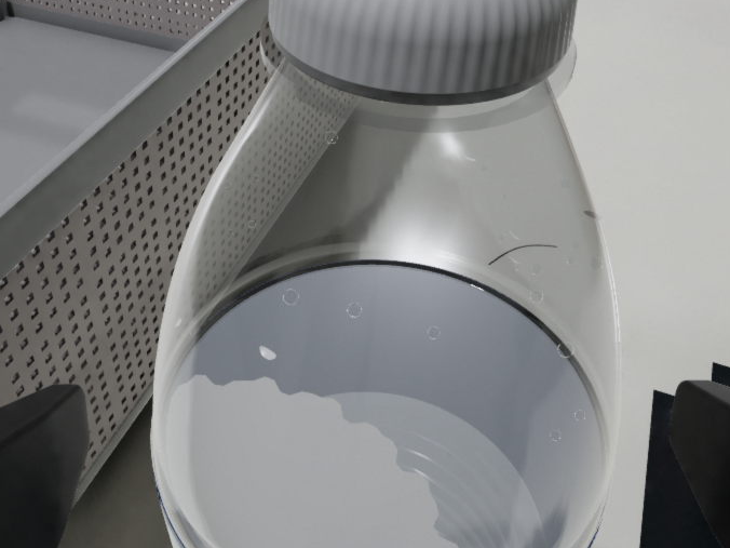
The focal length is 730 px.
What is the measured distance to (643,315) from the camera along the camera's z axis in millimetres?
313

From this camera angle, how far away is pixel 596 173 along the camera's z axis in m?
0.384

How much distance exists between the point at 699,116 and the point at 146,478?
1.185 ft

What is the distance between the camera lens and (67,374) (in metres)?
0.203

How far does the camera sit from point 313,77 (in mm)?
59

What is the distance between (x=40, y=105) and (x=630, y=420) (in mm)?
342

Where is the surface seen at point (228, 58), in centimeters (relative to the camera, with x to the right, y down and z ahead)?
(-4.3, -6.8, 23.1)

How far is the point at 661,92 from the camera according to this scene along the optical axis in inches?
17.57

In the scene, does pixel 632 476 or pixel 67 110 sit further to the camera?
pixel 67 110

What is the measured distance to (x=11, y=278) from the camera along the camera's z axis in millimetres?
165

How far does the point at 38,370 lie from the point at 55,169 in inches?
2.19

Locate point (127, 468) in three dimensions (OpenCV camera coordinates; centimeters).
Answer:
(-8.2, 6.7, 25.1)

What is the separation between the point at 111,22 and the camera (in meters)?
0.458

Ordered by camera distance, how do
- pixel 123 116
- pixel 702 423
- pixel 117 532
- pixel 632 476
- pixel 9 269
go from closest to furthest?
pixel 702 423 < pixel 9 269 < pixel 123 116 < pixel 117 532 < pixel 632 476

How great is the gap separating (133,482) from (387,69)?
225 mm

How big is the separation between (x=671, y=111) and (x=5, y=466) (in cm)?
42.9

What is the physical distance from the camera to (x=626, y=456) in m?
0.262

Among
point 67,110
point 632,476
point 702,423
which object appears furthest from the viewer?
point 67,110

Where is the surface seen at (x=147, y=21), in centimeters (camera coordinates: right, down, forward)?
(-13.3, -15.5, 44.8)

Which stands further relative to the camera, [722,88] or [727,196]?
[722,88]

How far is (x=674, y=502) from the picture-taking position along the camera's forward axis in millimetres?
250

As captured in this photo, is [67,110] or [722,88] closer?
[67,110]

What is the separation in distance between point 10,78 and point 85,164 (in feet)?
0.978
